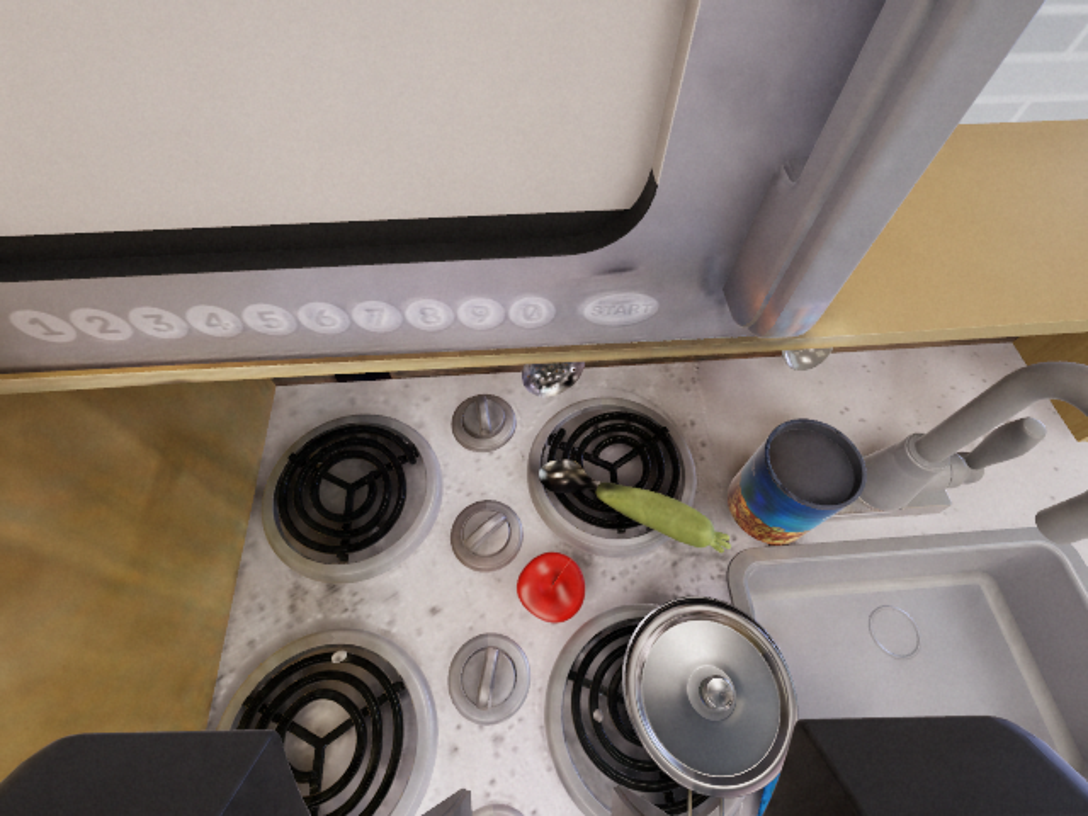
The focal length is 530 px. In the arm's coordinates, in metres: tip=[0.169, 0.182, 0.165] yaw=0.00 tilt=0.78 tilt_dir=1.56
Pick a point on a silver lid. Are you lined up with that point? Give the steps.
Silver lid: at (699, 709)
Where the gripper would land if it went straight down: (537, 751)
Offset right in the image ≈ 0.091 m
Offset up in the image ≈ 0.021 m
Image right, in the arm's axes = (cos(yaw), sin(yaw)) = (cos(0.00), sin(0.00)) = (1.000, 0.000)
Image up, in the arm's axes = (-sin(yaw), cos(yaw)) = (0.000, 1.000)
Move = offset right · image right + offset up · image up = 0.091 · (1.000, 0.000) + 0.021 · (0.000, 1.000) = (0.091, 0.021) m
Target = tip + move = (0.169, 0.182) + (0.091, 0.021) = (0.260, 0.203) m
Length of the move = √(0.091² + 0.021²) = 0.093 m
Lined up (within 0.02 m)? 0.093 ≥ 0.02, so no
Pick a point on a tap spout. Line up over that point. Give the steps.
Tap spout: at (1036, 390)
Where the gripper would land if it went straight down: (537, 751)
Offset right in the image ≈ 0.256 m
Offset up in the image ≈ 0.159 m
Image right, in the arm's axes = (cos(yaw), sin(yaw)) = (cos(0.00), sin(0.00)) = (1.000, 0.000)
Image up, in the arm's axes = (-sin(yaw), cos(yaw)) = (0.000, 1.000)
Move = offset right · image right + offset up · image up = 0.256 · (1.000, 0.000) + 0.159 · (0.000, 1.000) = (0.256, 0.159) m
Target = tip + move = (0.169, 0.182) + (0.256, 0.159) = (0.425, 0.341) m
Length of the move = √(0.256² + 0.159²) = 0.301 m
Lined up already (within 0.02 m)? 0.301 ≥ 0.02, so no
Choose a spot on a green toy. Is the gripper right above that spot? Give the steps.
Green toy: at (657, 514)
Where the gripper would land if it went straight down: (537, 751)
Offset right in the image ≈ 0.085 m
Offset up in the image ≈ 0.141 m
Image right, in the arm's axes = (cos(yaw), sin(yaw)) = (cos(0.00), sin(0.00)) = (1.000, 0.000)
Image up, in the arm's axes = (-sin(yaw), cos(yaw)) = (0.000, 1.000)
Move = offset right · image right + offset up · image up = 0.085 · (1.000, 0.000) + 0.141 · (0.000, 1.000) = (0.085, 0.141) m
Target = tip + move = (0.169, 0.182) + (0.085, 0.141) = (0.254, 0.323) m
Length of the move = √(0.085² + 0.141²) = 0.165 m
Lined up (within 0.02 m)? 0.165 ≥ 0.02, so no
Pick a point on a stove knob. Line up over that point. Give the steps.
Stove knob: at (481, 536)
Where the gripper would land if it went straight down: (537, 751)
Offset right in the image ≈ -0.039 m
Offset up in the image ≈ 0.130 m
Image right, in the arm's axes = (cos(yaw), sin(yaw)) = (cos(0.00), sin(0.00)) = (1.000, 0.000)
Image up, in the arm's axes = (-sin(yaw), cos(yaw)) = (0.000, 1.000)
Move = offset right · image right + offset up · image up = -0.039 · (1.000, 0.000) + 0.130 · (0.000, 1.000) = (-0.039, 0.130) m
Target = tip + move = (0.169, 0.182) + (-0.039, 0.130) = (0.130, 0.312) m
Length of the move = √((-0.039)² + 0.130²) = 0.136 m
Lined up already (within 0.02 m)? 0.136 ≥ 0.02, so no
